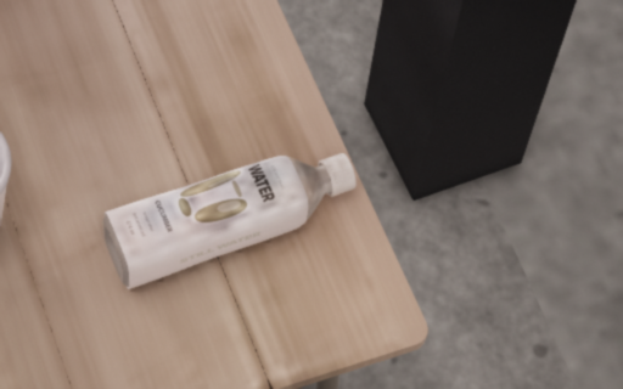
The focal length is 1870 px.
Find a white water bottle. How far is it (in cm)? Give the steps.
Position in the image: (187, 226)
Edge pixels: (109, 252), (329, 179)
Span in the image = √((329 − 109)² + (252 − 179)²) = 232 px
Real span ≈ 19.8 cm
Depth = focal length × real span / span in the image = 1870 × 19.8 / 232 = 159.6 cm
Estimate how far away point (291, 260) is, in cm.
161.1
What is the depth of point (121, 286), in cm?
158.8
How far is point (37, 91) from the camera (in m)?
1.674
